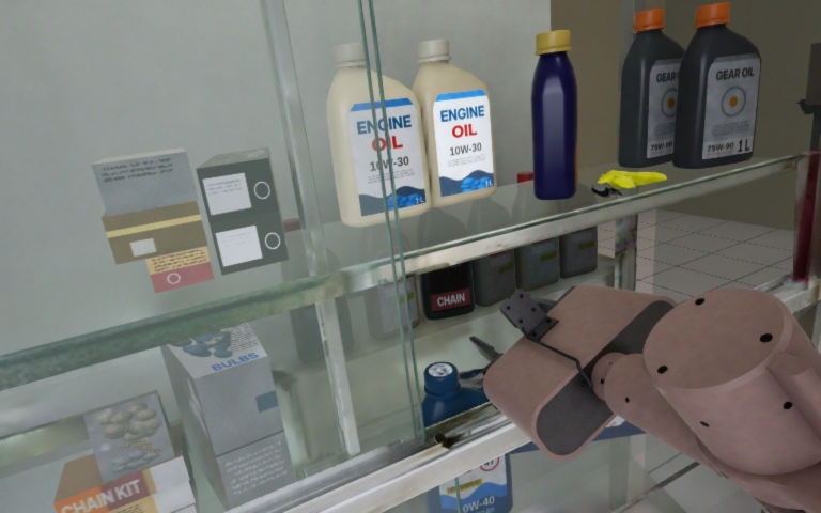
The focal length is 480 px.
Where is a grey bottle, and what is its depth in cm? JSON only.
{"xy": [731, 91], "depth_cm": 72.1}
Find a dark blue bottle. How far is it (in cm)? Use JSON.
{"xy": [547, 157], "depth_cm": 64.2}
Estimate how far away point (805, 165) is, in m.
0.69
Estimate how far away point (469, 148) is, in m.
0.69
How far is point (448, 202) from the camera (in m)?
0.70
